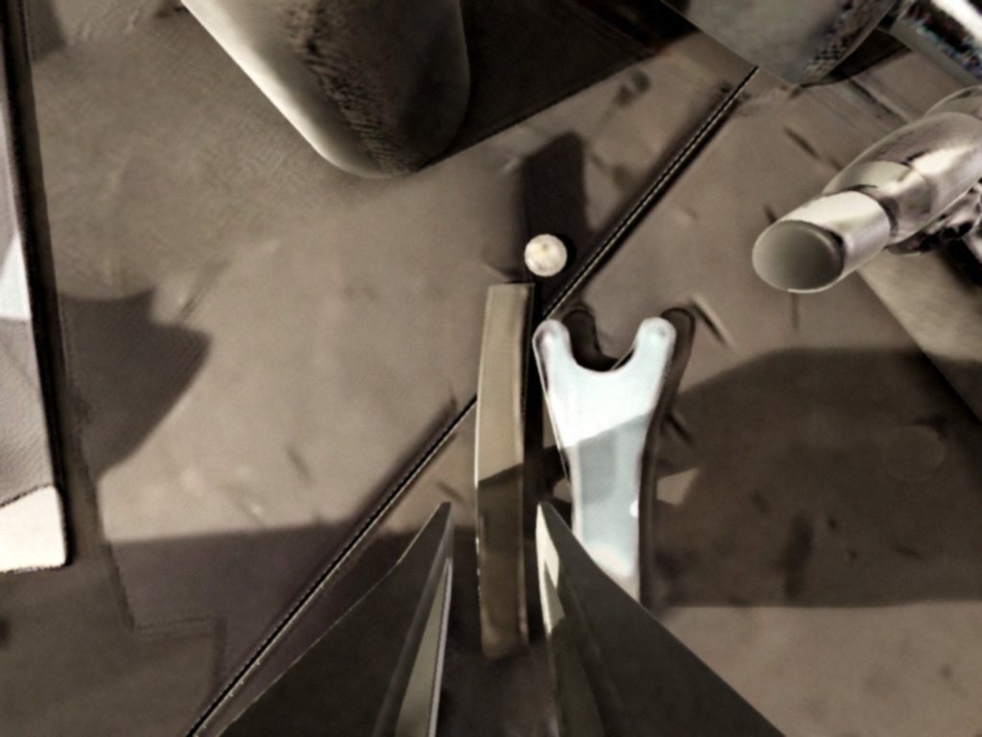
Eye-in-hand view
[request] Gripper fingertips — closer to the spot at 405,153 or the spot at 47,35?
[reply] the spot at 405,153
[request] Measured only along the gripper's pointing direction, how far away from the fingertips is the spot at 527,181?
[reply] 6 cm
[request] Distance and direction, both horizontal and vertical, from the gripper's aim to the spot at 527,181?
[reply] 1 cm right, then 9 cm up
